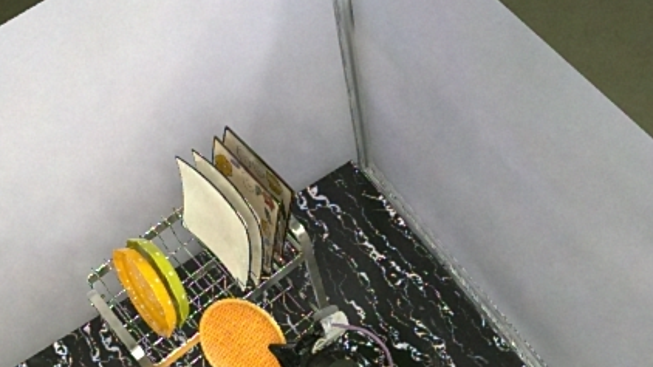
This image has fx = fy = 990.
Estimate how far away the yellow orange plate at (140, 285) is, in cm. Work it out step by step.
Actual size ~ 18.4 cm
Edges: (122, 249), (170, 334)
Apparent size = sqrt((170 - 122)**2 + (334 - 249)**2) = 98 px
Depth = focal length * actual size / apparent size = 990 * 18.4 / 98 = 185.9 cm
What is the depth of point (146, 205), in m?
2.16
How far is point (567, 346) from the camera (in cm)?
191.6
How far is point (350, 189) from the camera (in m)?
2.38
